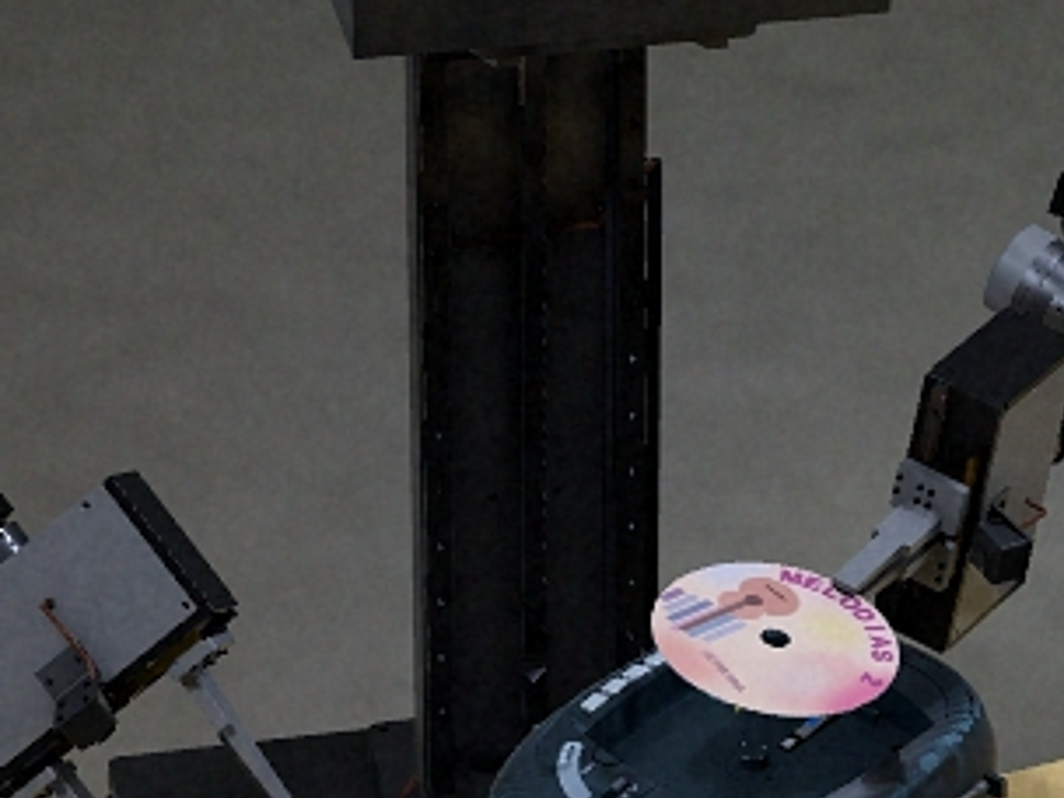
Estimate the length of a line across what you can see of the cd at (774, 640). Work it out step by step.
Real size: about 11.9 cm
Edge pixels: (655, 640), (895, 640)
Apparent size = 895 - 655 = 240 px
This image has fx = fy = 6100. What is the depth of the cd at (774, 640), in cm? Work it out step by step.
Depth = focal length * real size / apparent size = 6100 * 11.9 / 240 = 302.5 cm
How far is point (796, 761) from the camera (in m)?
3.099
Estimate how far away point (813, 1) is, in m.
3.315
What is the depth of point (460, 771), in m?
3.862
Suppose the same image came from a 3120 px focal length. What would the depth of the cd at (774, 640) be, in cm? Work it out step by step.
Depth = focal length * real size / apparent size = 3120 * 11.9 / 240 = 154.7 cm
